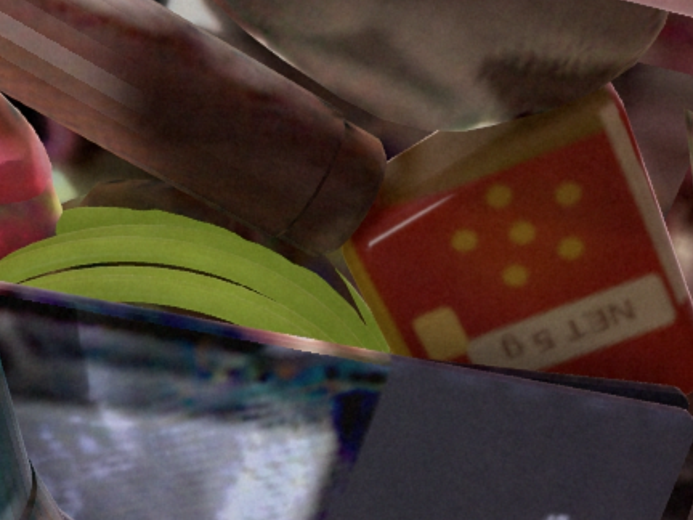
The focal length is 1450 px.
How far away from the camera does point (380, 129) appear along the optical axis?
0.578 ft

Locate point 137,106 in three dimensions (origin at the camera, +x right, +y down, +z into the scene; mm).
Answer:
(-22, -16, 155)

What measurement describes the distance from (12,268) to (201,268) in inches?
0.86

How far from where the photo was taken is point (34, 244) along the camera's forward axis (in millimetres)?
168

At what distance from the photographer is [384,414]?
15.8cm

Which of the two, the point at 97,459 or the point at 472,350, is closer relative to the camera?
the point at 97,459

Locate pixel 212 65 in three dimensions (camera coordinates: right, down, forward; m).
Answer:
(-0.014, -0.021, 0.157)

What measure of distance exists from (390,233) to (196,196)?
2.2 cm

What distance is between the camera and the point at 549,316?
0.565 ft

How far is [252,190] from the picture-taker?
16.1cm

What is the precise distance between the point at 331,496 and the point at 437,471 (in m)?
0.01

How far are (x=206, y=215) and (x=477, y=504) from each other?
0.151 feet

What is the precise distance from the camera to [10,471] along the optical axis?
0.420ft

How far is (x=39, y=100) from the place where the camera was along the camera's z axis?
0.15 meters

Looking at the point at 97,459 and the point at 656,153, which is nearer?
the point at 97,459

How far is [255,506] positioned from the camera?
0.521 feet

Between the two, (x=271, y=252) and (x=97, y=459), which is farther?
(x=271, y=252)
